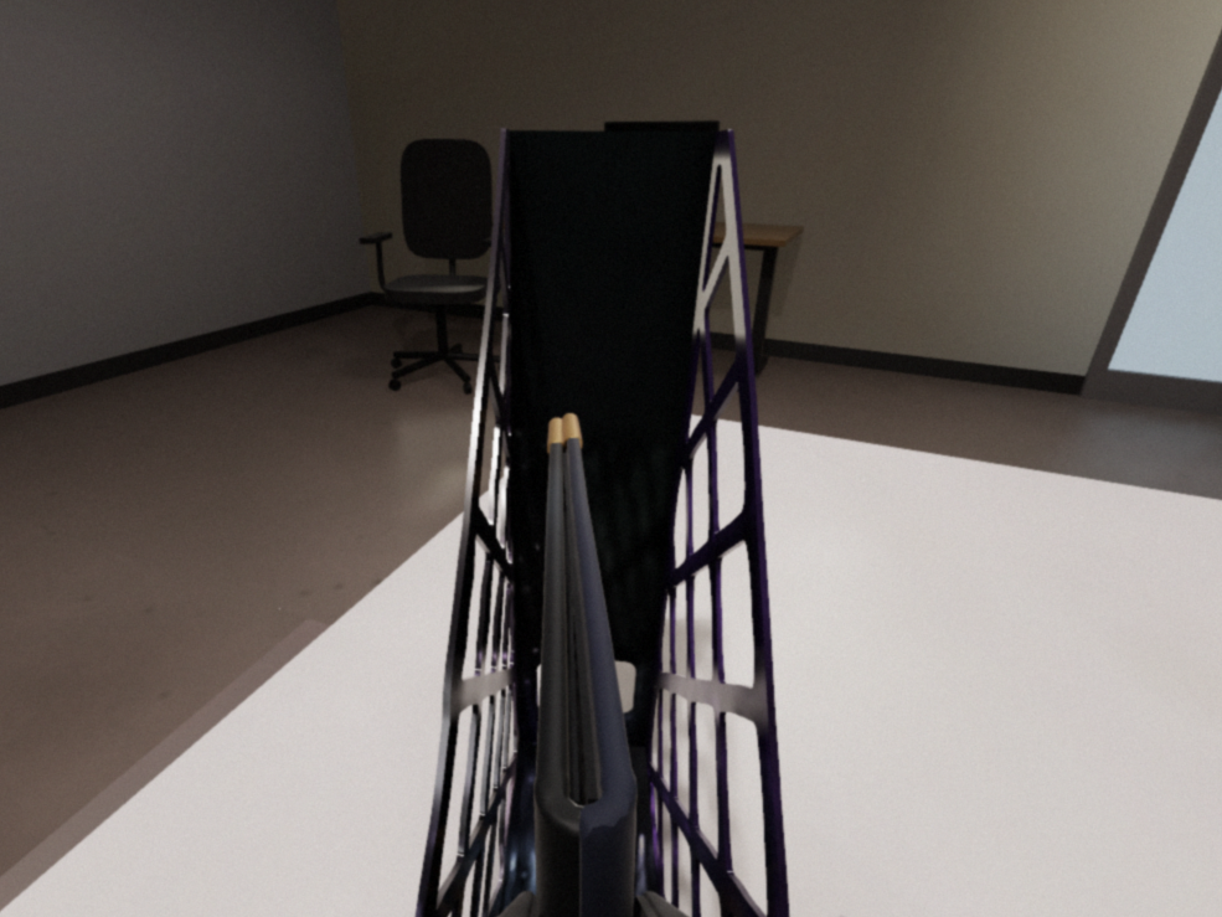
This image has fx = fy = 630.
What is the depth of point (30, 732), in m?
1.264
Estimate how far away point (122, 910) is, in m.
0.271
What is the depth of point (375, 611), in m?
0.449
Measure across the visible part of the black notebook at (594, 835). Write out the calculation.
Real size ≈ 1.1 cm
Endpoints: (535, 835), (636, 835)
Size in the image = 636 − 535 = 101 px
